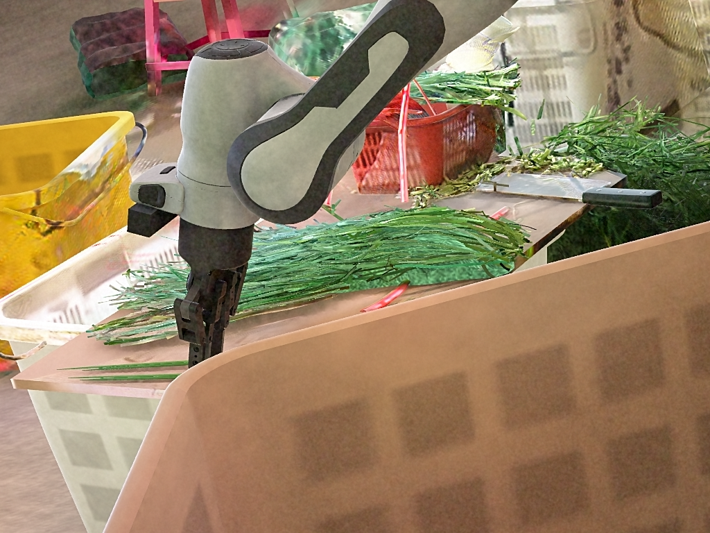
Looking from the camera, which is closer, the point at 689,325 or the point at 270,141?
the point at 689,325

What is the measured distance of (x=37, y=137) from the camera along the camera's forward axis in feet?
11.494

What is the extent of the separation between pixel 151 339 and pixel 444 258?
0.337m

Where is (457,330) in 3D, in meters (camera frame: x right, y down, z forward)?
(0.055, 0.034, 1.031)

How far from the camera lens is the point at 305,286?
2.162 meters

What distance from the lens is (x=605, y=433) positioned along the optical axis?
3.518 feet

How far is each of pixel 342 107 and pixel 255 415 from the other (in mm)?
743

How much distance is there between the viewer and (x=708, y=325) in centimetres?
107.2

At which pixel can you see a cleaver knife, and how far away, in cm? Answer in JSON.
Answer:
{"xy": [564, 185], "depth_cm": 238.8}

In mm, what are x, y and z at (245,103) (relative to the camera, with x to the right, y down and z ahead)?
(-104, -156, 1825)

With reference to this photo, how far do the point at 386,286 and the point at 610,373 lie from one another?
3.633 feet

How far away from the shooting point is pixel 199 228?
1.885 meters

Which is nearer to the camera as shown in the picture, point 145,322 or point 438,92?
point 145,322

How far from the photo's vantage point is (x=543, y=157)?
2.507 meters

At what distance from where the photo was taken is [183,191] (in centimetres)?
187.3

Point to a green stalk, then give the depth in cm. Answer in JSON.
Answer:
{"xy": [125, 377], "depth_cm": 202.7}

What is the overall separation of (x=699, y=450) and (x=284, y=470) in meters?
0.245

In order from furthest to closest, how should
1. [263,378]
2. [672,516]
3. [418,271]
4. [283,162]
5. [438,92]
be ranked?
1. [438,92]
2. [418,271]
3. [283,162]
4. [672,516]
5. [263,378]

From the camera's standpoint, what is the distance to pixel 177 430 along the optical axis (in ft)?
3.063
